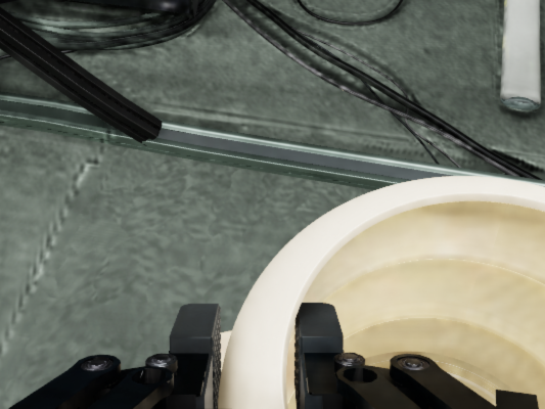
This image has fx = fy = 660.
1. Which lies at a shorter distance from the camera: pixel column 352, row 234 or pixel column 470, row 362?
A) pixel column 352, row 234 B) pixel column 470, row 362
A) pixel column 352, row 234
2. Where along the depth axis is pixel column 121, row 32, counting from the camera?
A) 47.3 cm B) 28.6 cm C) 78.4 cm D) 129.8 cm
D) 129.8 cm
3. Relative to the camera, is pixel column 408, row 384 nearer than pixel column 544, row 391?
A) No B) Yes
B) Yes
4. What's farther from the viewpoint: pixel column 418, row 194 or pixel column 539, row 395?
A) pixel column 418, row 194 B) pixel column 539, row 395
B) pixel column 539, row 395
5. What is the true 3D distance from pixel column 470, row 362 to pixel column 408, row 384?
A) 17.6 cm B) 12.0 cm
B) 12.0 cm
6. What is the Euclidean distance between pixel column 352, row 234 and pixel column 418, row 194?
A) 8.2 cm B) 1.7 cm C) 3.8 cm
B) 1.7 cm
